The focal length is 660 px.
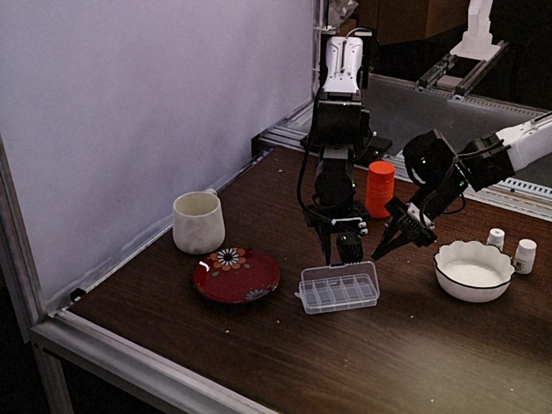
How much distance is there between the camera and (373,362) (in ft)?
3.384

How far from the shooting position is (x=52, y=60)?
1052 mm

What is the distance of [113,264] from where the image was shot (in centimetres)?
132.7

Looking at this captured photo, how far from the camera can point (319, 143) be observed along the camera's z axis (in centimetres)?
104.1

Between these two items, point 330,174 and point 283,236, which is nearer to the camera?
point 330,174

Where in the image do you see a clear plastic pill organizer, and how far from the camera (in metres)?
(335, 288), 1.119 metres

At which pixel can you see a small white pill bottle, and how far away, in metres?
[521, 263], 1.199 metres

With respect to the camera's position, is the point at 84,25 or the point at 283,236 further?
the point at 283,236

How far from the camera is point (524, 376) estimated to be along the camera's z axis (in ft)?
3.296

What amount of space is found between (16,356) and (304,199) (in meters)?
0.658

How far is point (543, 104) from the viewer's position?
247.6 cm

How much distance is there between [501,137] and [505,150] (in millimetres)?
38

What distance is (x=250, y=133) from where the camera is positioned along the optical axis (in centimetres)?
164.1

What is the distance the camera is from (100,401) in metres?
1.939

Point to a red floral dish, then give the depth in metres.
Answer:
[215, 282], 1.184 metres

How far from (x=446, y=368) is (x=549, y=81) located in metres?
1.988

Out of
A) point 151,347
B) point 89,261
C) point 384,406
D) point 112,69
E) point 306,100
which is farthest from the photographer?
point 306,100

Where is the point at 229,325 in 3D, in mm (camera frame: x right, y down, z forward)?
(-77, 197, 1105)

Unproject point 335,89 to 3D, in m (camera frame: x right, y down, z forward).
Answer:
(0.095, -0.187, 1.056)

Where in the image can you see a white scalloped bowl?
(468, 268)

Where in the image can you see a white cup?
(193, 236)

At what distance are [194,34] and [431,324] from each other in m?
0.727
